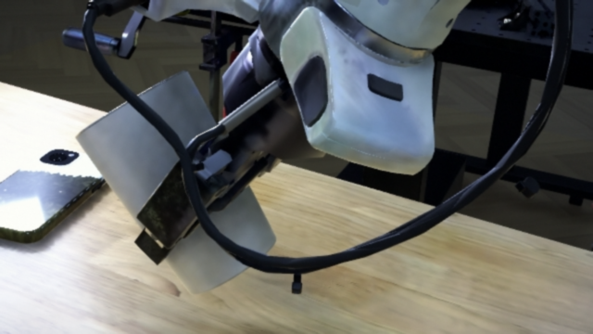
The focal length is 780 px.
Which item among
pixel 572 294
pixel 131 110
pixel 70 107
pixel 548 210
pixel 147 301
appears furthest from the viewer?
pixel 548 210

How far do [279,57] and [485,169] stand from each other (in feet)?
6.233

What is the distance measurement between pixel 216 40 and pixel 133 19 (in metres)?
0.165

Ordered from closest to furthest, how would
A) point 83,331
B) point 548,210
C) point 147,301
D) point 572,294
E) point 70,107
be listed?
1. point 83,331
2. point 147,301
3. point 572,294
4. point 70,107
5. point 548,210

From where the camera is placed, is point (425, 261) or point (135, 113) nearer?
point (135, 113)

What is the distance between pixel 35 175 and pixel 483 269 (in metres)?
0.390

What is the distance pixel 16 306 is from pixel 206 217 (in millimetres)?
251

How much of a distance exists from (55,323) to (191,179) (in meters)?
0.229

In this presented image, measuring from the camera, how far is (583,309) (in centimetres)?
58.0

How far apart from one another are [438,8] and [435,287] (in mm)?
285

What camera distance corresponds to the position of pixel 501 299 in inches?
23.01

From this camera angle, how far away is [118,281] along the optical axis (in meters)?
0.570

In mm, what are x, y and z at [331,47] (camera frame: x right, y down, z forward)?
(16, -55, 361)

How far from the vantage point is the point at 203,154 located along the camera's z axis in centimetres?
46.0

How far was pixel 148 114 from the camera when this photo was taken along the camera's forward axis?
35.1 centimetres

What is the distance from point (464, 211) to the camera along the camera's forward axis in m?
2.133

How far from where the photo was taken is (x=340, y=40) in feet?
1.201

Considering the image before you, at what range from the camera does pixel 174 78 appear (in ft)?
1.589

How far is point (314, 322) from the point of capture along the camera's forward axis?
1.781ft

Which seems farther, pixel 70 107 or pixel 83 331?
pixel 70 107

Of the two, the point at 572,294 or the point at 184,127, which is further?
the point at 572,294

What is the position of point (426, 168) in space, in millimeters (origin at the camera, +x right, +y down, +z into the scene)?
(169, 2, 1011)

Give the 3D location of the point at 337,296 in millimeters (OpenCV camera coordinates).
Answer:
(30, 95, 573)
